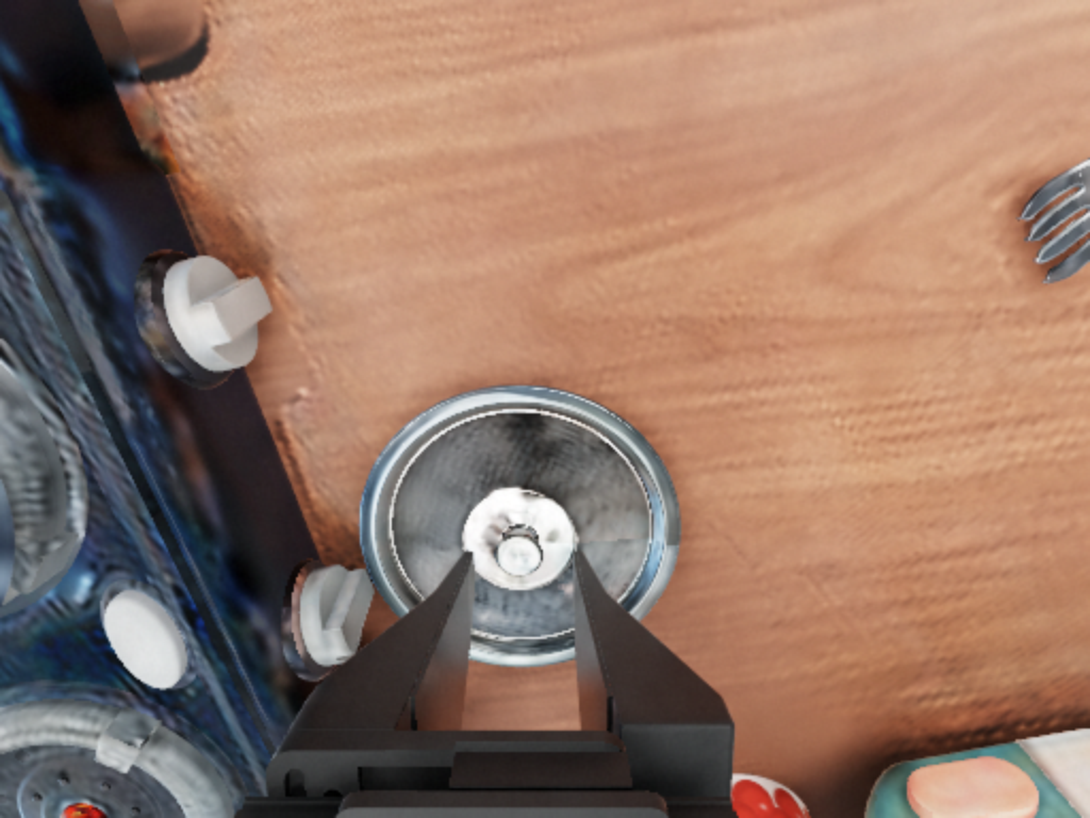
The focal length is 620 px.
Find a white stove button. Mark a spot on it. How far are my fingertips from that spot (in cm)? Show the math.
Where the fingertips would meet: at (523, 569), depth ≈ 18.8 cm
White stove button: at (147, 631), depth ≈ 15.6 cm
Forward = object depth - fingertip depth = 15.6 - 18.8 = -3.2 cm
Right of the fingertips ≈ -9.3 cm
Down from the fingertips ≈ 0.8 cm
Total distance = sqrt(forward^2 + right^2 + down^2) = sqrt((-3.2)^2 + (-9.3)^2 + 0.8^2) = 9.9 cm
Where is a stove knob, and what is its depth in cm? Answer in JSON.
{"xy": [228, 309], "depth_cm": 14.8}
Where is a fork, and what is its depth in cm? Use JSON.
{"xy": [1059, 186], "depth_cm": 15.9}
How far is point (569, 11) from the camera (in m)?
0.149
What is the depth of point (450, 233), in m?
0.167
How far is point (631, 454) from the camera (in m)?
0.185
